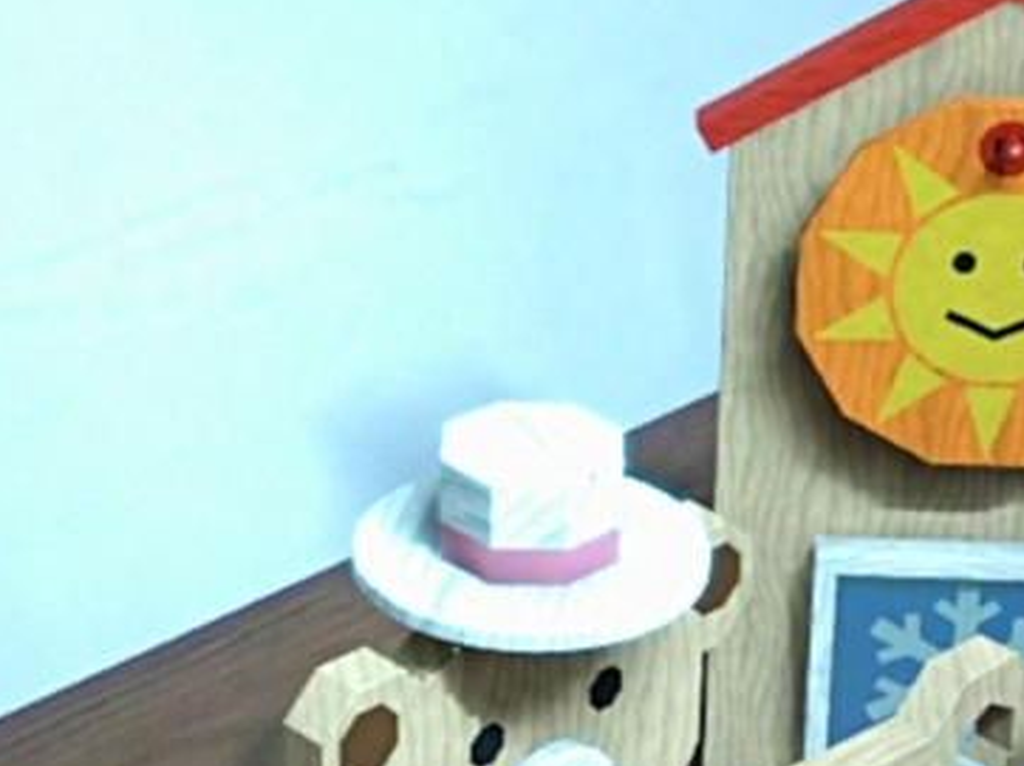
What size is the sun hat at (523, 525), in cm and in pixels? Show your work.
True size: about 6.9 cm
Endpoints: (359, 525), (698, 525)
Size in the image = 698 - 359 = 339 px
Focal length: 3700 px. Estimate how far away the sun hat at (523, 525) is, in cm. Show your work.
Distance = focal length * true size / size in the image = 3700 * 6.9 / 339 = 75.3 cm
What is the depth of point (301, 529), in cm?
128.3
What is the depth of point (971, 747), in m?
0.89
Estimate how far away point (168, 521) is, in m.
1.24
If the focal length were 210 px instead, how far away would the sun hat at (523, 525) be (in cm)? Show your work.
Distance = focal length * true size / size in the image = 210 * 6.9 / 339 = 4.3 cm
